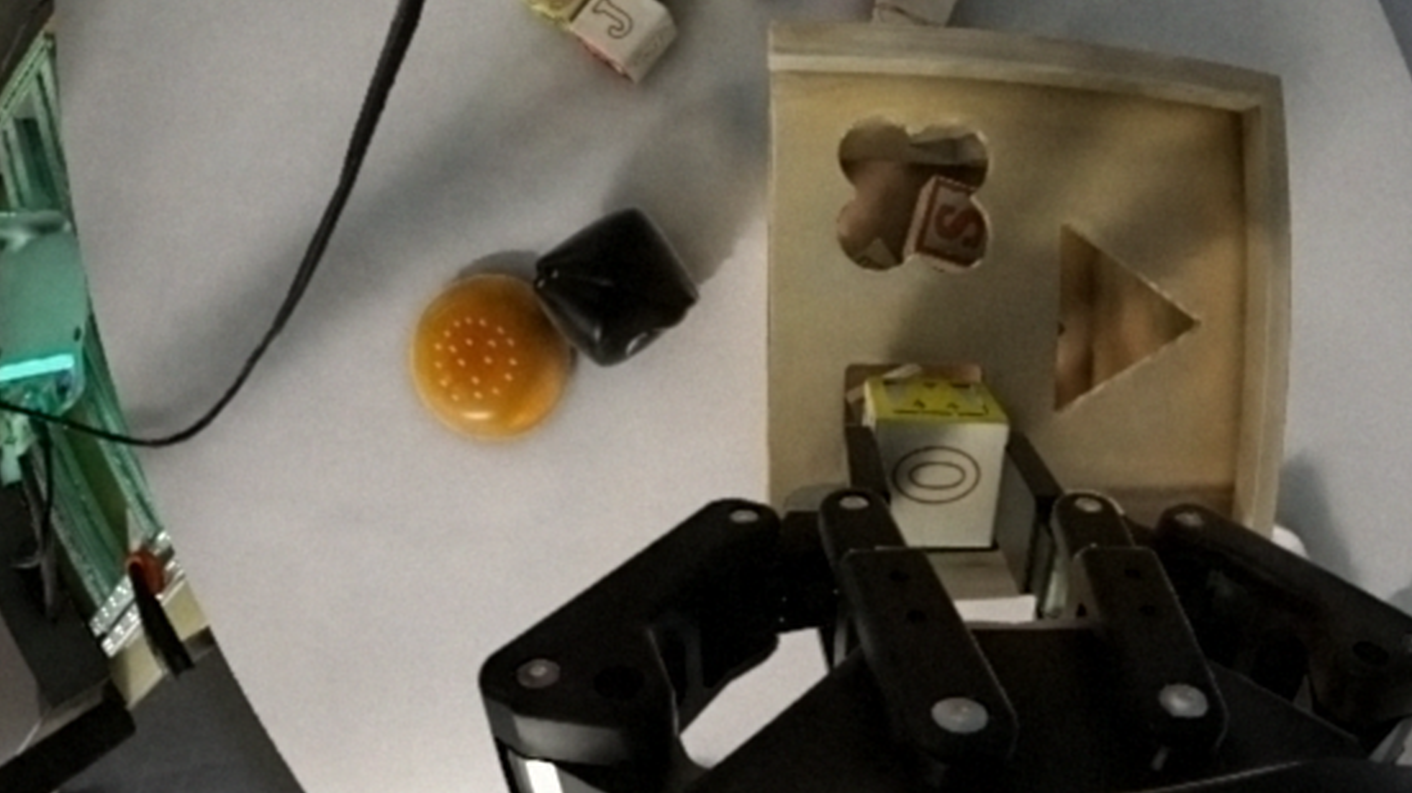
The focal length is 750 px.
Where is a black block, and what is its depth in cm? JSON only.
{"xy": [643, 286], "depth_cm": 26.2}
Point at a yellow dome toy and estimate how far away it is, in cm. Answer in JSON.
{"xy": [512, 383], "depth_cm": 29.5}
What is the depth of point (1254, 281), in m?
0.176
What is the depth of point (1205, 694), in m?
0.069
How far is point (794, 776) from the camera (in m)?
0.068
